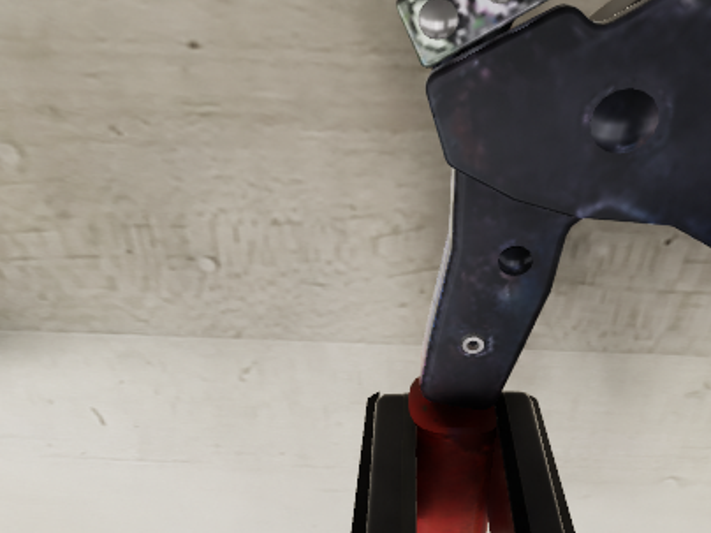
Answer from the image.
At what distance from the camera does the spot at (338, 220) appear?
About 114 millimetres
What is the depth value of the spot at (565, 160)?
About 61 millimetres
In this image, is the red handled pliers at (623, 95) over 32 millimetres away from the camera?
Yes
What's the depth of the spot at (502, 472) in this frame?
About 80 millimetres
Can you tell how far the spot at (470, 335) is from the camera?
About 79 millimetres
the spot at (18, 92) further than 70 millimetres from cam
Yes
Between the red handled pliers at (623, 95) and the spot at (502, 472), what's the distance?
About 52 millimetres
